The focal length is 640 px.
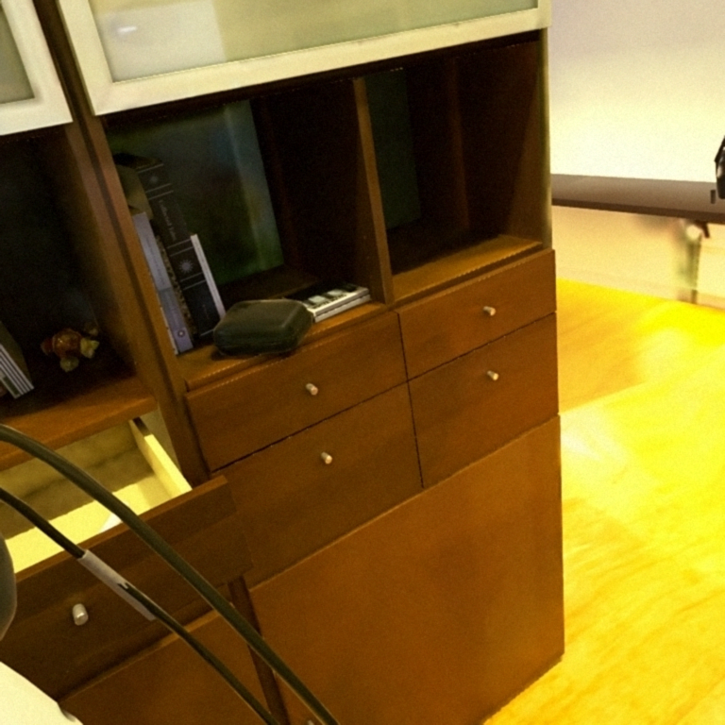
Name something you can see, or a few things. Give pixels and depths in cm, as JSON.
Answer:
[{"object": "black case", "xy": [281, 327], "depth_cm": 88.4}, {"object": "flat book", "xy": [314, 301], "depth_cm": 101.7}, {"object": "drawer", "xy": [313, 497], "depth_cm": 102.0}]

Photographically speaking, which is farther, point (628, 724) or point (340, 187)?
point (628, 724)

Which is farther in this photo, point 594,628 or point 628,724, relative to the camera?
point 594,628

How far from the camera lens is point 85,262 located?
37.32 inches

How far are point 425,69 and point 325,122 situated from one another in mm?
399

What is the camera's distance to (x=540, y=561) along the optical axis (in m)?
1.43

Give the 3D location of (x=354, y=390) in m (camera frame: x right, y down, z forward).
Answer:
(-0.012, 0.043, 0.999)

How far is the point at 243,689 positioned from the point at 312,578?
0.74 m

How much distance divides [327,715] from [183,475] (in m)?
0.67

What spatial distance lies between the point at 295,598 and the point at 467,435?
1.357 ft

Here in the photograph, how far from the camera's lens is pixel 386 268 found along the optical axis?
0.98 meters

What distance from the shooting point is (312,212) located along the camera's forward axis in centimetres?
110.0

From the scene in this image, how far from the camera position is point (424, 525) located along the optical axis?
1.18 meters

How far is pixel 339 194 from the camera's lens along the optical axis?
3.287 ft

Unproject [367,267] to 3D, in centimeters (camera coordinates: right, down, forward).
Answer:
(0.8, -14.9, 101.0)

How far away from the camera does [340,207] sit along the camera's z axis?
3.325 feet

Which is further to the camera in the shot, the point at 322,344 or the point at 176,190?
the point at 176,190

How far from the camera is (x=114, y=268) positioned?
0.77 meters
